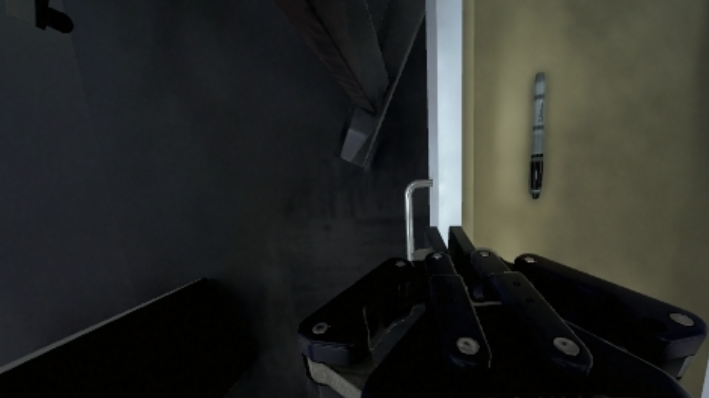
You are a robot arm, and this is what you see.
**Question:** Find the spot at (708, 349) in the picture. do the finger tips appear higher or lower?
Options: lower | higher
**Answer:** higher

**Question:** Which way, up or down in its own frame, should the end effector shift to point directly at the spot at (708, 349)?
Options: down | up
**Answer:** down

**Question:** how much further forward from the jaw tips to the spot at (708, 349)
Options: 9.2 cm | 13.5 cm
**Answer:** 9.2 cm

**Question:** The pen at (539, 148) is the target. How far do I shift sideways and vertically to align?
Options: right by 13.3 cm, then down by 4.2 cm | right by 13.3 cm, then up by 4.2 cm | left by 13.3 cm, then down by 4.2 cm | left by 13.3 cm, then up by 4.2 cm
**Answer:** right by 13.3 cm, then up by 4.2 cm

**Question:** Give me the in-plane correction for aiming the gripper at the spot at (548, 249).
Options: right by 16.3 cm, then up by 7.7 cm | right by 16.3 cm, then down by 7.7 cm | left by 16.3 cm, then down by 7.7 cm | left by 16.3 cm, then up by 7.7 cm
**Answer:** right by 16.3 cm, then down by 7.7 cm

